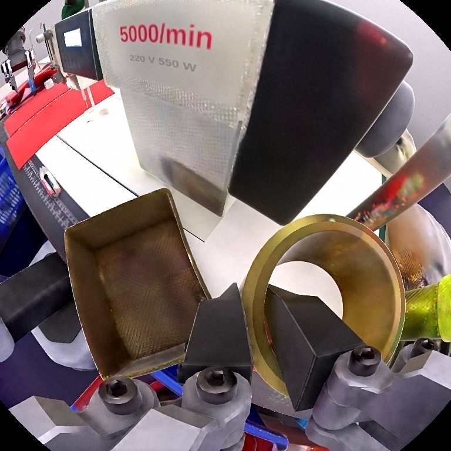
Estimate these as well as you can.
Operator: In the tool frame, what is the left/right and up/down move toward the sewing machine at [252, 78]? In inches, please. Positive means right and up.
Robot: (0.2, 4.3)
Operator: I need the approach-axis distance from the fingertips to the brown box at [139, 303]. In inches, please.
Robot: 3.4
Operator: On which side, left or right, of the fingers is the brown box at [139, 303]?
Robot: left
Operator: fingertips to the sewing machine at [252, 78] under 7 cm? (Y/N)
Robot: N
